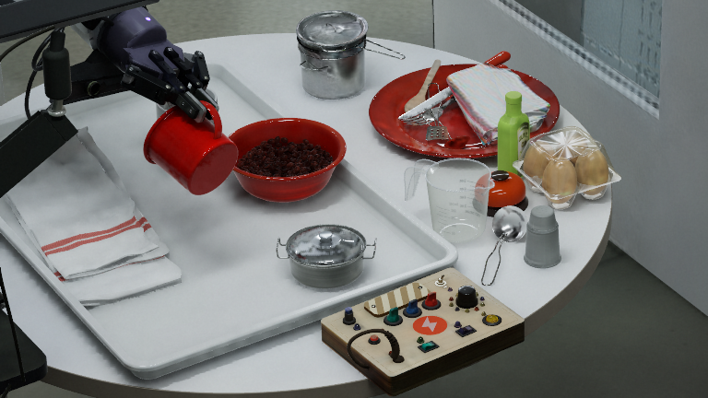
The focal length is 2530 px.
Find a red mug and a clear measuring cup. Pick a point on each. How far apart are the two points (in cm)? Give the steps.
Red mug: at (203, 167), depth ≈ 304.0 cm
Clear measuring cup: at (452, 187), depth ≈ 319.9 cm
Difference in the image plane ≈ 30.6 cm
Depth difference = 319.9 - 304.0 = 15.9 cm
Total distance = sqrt(difference in the image plane^2 + depth difference^2) = sqrt(30.6^2 + 15.9^2) = 34.5 cm
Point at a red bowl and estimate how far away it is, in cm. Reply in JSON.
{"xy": [292, 127], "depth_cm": 333.7}
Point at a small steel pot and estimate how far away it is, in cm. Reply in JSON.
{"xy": [300, 273], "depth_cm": 307.8}
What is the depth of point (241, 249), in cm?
316.9
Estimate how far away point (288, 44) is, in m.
3.655
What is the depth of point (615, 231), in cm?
451.0
